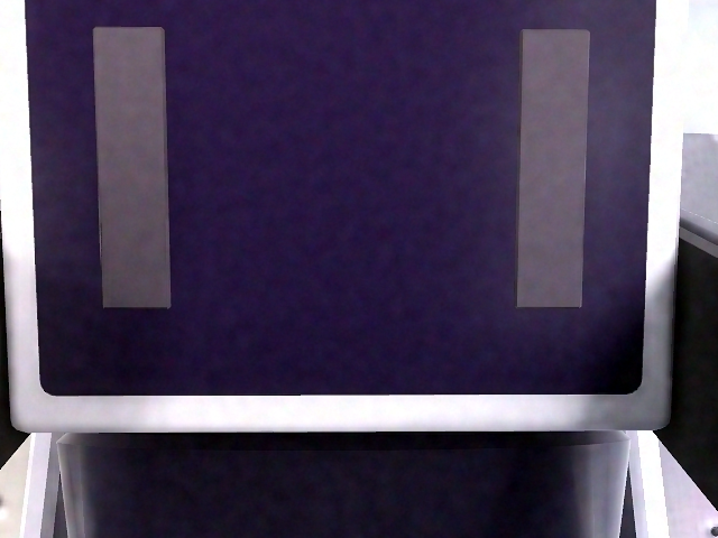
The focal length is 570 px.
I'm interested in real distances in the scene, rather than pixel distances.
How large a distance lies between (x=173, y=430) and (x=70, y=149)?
0.038 m

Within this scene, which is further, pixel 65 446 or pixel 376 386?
pixel 65 446

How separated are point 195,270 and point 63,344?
0.019m

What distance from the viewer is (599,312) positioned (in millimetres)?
73

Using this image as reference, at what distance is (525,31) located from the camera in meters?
0.070

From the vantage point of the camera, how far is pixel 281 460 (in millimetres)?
81

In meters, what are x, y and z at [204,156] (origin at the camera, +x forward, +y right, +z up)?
(0.071, -0.019, 0.014)

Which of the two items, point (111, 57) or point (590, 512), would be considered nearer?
point (111, 57)

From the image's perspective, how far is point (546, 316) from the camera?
7.3 cm

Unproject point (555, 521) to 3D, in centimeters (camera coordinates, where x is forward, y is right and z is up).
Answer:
(8.7, 3.0, -3.9)

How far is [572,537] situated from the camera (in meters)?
0.088

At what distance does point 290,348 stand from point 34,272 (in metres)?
0.034

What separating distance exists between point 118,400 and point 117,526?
27 millimetres

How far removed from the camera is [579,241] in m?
0.072

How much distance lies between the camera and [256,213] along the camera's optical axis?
0.072 m

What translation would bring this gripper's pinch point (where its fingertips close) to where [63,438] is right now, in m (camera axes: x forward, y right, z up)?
(0.016, -0.055, -0.029)

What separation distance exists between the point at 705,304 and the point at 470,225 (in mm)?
30

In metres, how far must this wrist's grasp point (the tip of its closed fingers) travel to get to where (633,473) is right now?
0.094

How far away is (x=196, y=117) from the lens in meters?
0.071

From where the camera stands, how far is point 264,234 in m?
0.072

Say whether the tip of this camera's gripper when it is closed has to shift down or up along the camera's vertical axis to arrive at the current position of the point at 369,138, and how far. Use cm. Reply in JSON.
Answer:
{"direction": "up", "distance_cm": 2.0}

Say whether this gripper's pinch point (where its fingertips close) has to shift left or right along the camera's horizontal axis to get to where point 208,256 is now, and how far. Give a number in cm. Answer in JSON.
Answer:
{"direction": "left", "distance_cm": 1.7}

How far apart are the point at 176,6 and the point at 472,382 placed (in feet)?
0.196

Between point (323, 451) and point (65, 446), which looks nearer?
point (323, 451)

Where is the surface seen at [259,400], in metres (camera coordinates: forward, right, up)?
(0.074, -0.013, -0.017)
